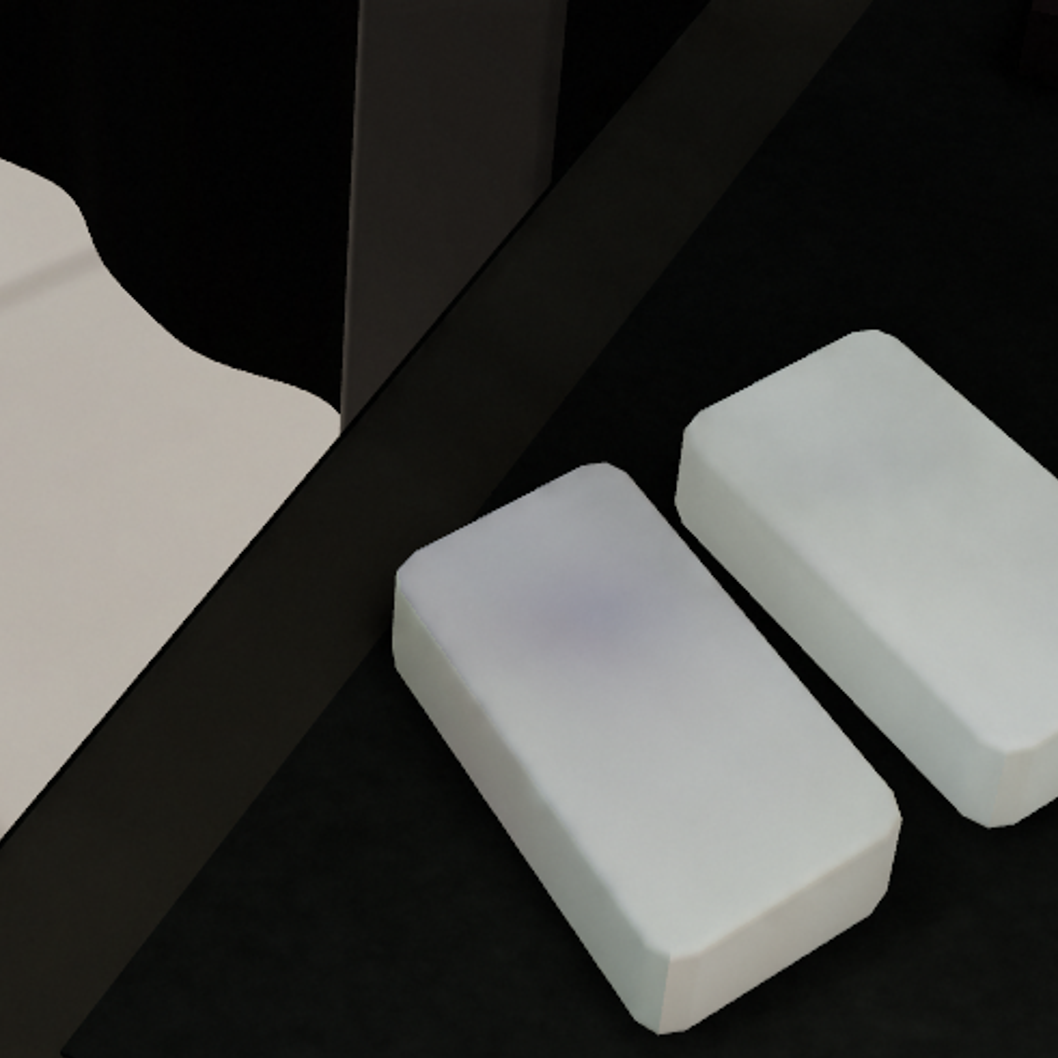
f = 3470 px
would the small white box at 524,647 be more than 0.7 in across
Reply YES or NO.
YES
